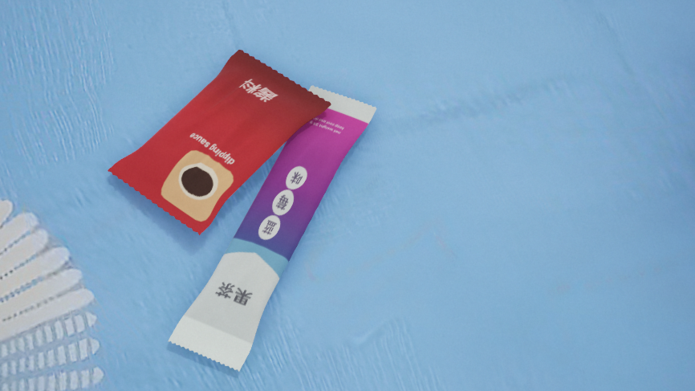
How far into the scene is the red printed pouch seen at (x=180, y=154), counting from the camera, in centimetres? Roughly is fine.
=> ~70 cm
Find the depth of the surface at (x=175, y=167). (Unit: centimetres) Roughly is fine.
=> ~70 cm
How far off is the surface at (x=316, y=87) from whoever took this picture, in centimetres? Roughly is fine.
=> ~73 cm
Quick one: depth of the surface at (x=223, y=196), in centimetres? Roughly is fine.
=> ~69 cm
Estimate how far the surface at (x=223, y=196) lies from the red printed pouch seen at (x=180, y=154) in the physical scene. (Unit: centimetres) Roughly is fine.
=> ~3 cm
